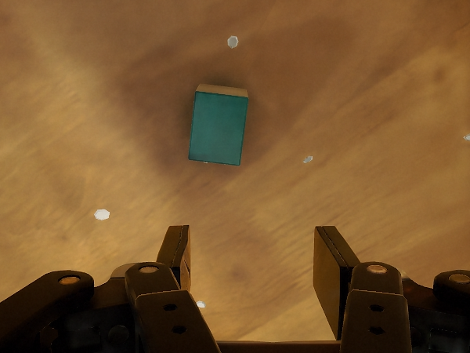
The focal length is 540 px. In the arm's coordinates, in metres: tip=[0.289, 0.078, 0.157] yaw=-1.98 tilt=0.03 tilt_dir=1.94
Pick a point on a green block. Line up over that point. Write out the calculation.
Green block: at (210, 126)
Where the gripper would land: (245, 180)
Error right in the image ≈ -0.016 m
Error up in the image ≈ 0.034 m
Image right, in the arm's axes = (cos(yaw), sin(yaw)) = (cos(-1.98), sin(-1.98)) = (-0.398, -0.917)
Image up, in the arm's axes = (-sin(yaw), cos(yaw)) = (0.917, -0.398)
Move = error right × image right + error up × image up = -0.016 × (-0.398, -0.917) + 0.034 × (0.917, -0.398) = (0.038, 0.001) m
New position = tip + move = (0.289, 0.078) + (0.038, 0.001) = (0.327, 0.079) m
Distance to move = √(0.038² + 0.001²) = 0.038 m
Lined up before the move (within 0.02 m)? 0.038 ≥ 0.02, so no
